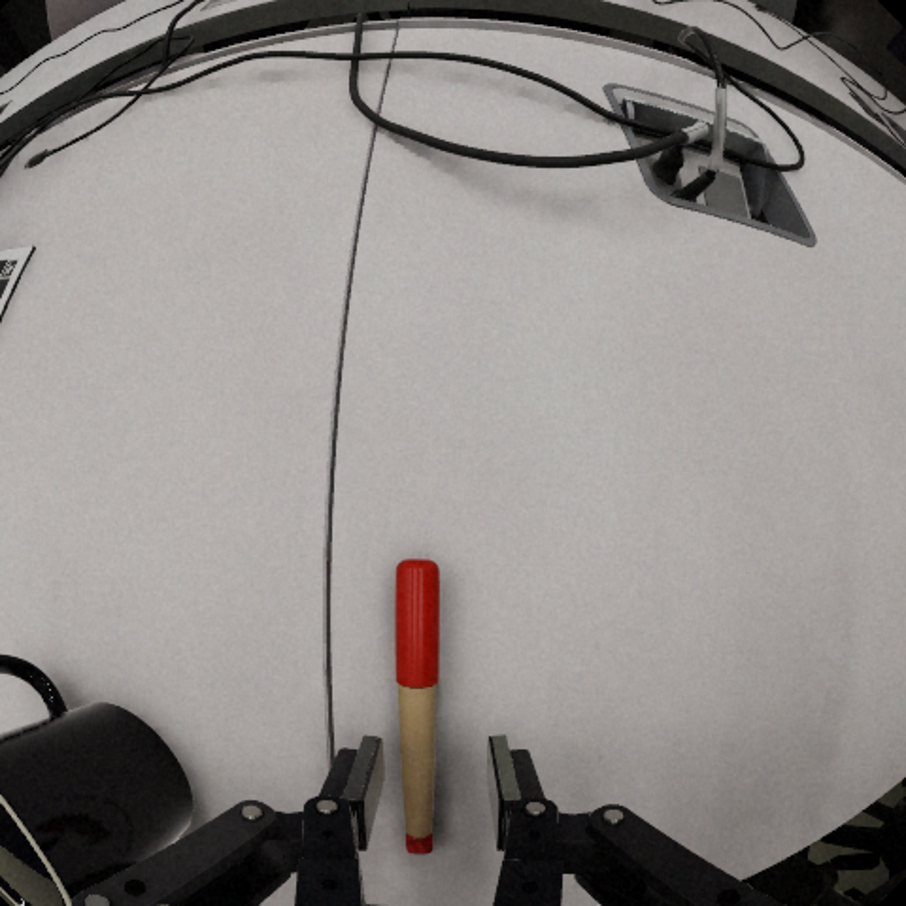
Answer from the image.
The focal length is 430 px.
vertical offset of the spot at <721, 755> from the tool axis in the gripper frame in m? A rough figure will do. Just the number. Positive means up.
-0.04
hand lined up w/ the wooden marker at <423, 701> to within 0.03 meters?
Yes
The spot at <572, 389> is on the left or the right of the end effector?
right
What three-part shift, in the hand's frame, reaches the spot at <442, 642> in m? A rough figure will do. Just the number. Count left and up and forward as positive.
0.00, 0.03, 0.03
